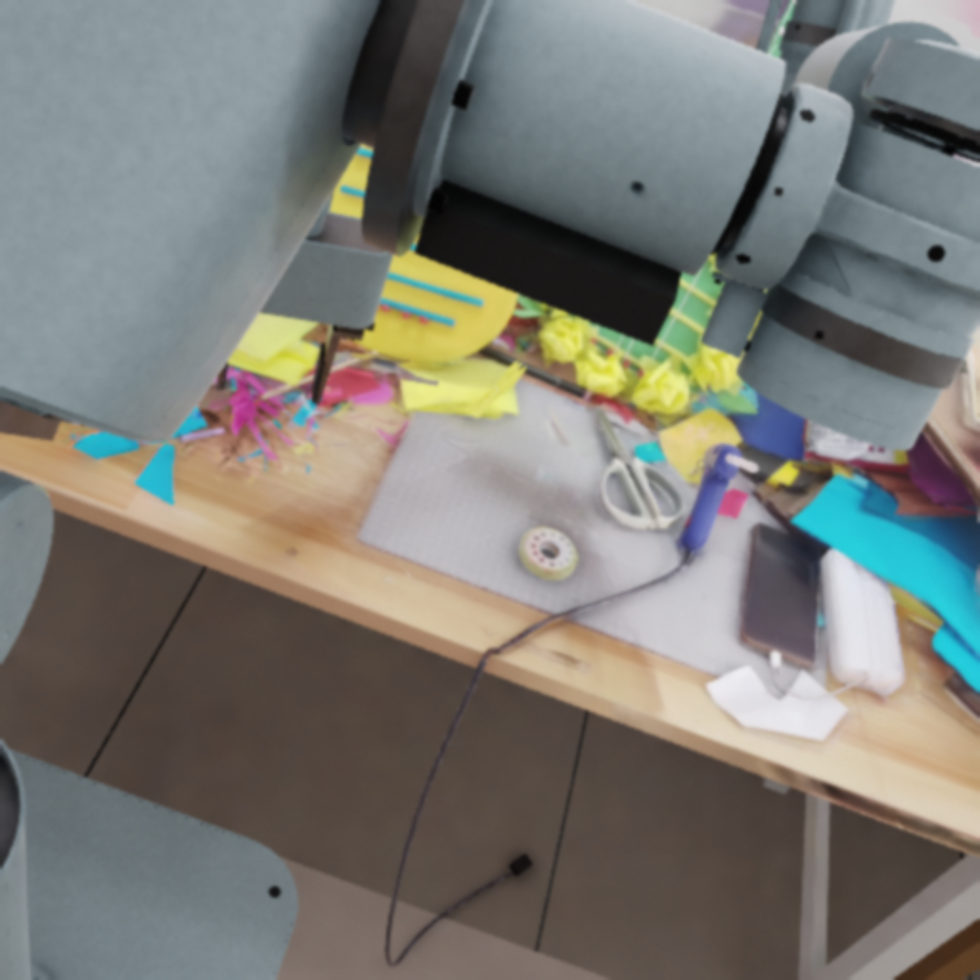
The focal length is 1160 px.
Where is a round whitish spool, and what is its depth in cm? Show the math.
Location: (548, 536)
Opposite edges: (520, 539), (573, 566)
Apparent size = √((573 - 520)² + (566 - 539)²) = 59 px
True size ≈ 5.5 cm
Depth = focal length · true size / apparent size = 1160 · 5.5 / 59 = 108.1 cm
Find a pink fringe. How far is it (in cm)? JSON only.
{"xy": [242, 406], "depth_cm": 108.6}
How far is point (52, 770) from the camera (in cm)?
121.7
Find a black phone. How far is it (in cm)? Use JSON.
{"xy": [779, 626], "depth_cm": 110.0}
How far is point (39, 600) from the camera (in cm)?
176.2
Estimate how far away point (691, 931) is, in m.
1.696
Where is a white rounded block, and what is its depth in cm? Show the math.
Location: (868, 647)
Opposite edges: (825, 625), (895, 616)
Apparent size = √((895 - 825)² + (625 - 616)²) = 71 px
True size ≈ 7.1 cm
Depth = focal length · true size / apparent size = 1160 · 7.1 / 71 = 116.0 cm
